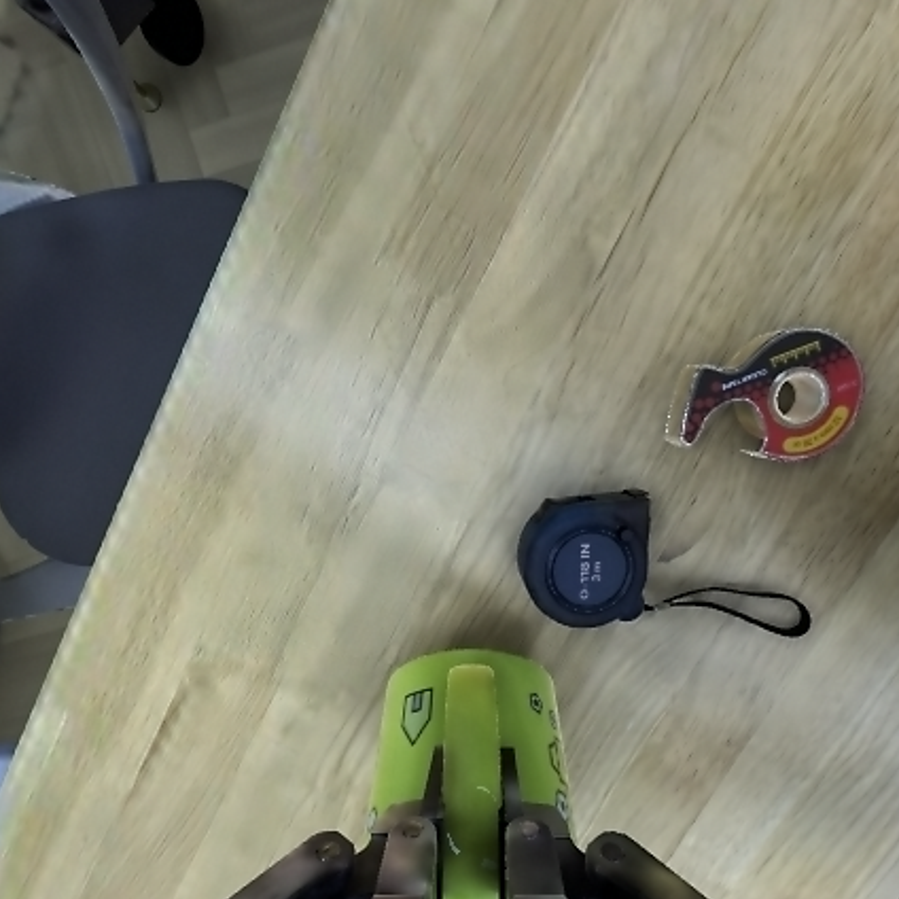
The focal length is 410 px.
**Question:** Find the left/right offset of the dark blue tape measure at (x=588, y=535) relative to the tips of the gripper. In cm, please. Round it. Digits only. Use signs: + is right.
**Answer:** 5

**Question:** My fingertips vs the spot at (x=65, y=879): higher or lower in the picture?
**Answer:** higher

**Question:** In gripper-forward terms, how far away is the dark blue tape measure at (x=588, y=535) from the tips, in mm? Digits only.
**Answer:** 33

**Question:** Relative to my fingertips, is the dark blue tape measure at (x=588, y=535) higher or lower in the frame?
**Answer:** higher

